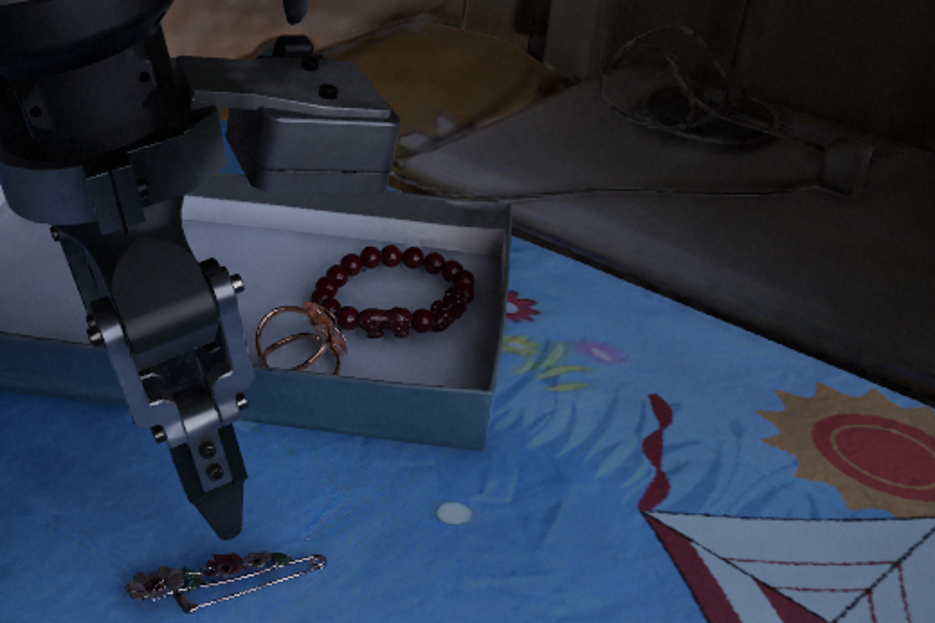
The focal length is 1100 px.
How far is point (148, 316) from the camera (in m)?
0.284
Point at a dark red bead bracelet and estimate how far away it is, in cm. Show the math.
Pixel: (462, 296)
Opposite edges: (311, 291), (473, 291)
Size in the image = 473 - 311 = 162 px
Physical size ~ 8.4 cm
Depth = focal length * physical size / size in the image = 1100 * 8.4 / 162 = 57.0 cm
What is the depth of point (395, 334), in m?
0.546
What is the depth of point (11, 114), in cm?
27.1
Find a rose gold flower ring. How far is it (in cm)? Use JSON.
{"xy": [328, 332], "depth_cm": 50.8}
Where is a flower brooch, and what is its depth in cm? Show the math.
Pixel: (168, 578)
Opposite edges: (131, 598), (325, 558)
Size in the image = sqrt((325 - 131)**2 + (598 - 558)**2) = 198 px
Physical size ~ 7.5 cm
Depth = focal length * physical size / size in the image = 1100 * 7.5 / 198 = 41.7 cm
